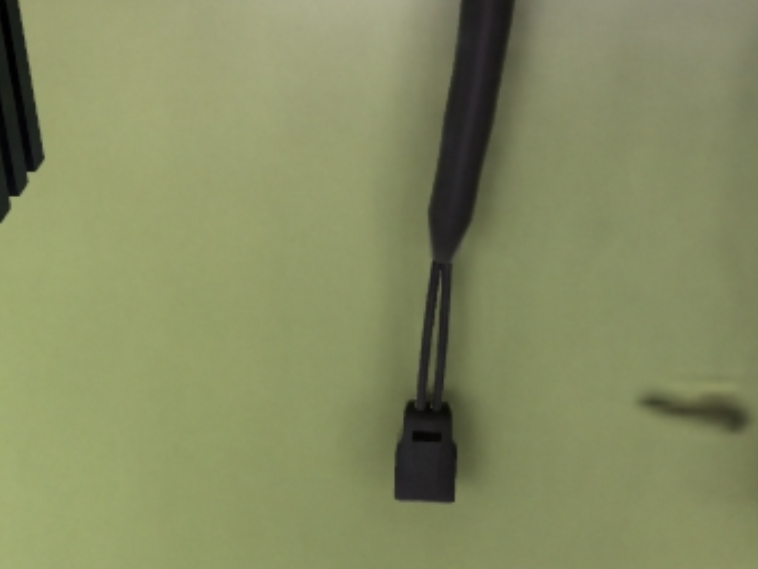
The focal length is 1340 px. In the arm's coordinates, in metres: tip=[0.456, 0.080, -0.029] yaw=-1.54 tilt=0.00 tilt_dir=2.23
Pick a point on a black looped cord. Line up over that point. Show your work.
Black looped cord: at (462, 166)
Going straight down, the gripper lands: above the image
Error right in the image ≈ 0.000 m
Error up in the image ≈ -0.038 m
Image right, in the arm's axes = (cos(yaw), sin(yaw)) = (cos(-1.54), sin(-1.54)) = (0.031, -1.000)
Image up, in the arm's axes = (-sin(yaw), cos(yaw)) = (1.000, 0.031)
Move = error right × image right + error up × image up = 0.000 × (0.031, -1.000) + (-0.038) × (1.000, 0.031) = (-0.038, -0.001) m
Target = tip + move = (0.456, 0.080) + (-0.038, -0.001) = (0.418, 0.079) m
Distance to move = √((-0.038)² + (-0.001)²) = 0.038 m
Lined up to begin with (within 0.02 m)? 0.038 ≥ 0.02, so no
